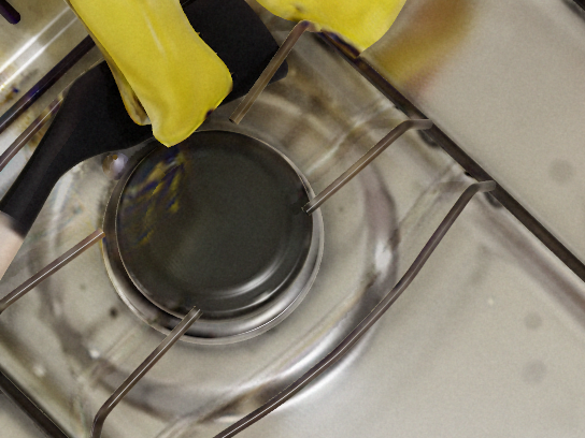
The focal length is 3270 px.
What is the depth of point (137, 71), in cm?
112.8
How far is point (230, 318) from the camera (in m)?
1.166
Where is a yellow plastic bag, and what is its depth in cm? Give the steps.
Pixel: (155, 93)
Endpoints: (113, 76), (194, 30)
Span in pixels = sqrt((194 - 113)**2 + (76 - 30)**2) = 93 px
Physical span ~ 3.3 cm
Depth = focal length * physical span / span in pixels = 3270 * 3.3 / 93 = 116.0 cm
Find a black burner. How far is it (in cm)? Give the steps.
Pixel: (248, 227)
Endpoints: (115, 227), (312, 227)
Span in pixels = 312 - 115 = 197 px
Physical span ~ 7.1 cm
Depth = focal length * physical span / span in pixels = 3270 * 7.1 / 197 = 117.9 cm
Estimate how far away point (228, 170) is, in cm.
117.5
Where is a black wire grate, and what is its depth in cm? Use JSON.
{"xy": [5, 385], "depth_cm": 116.7}
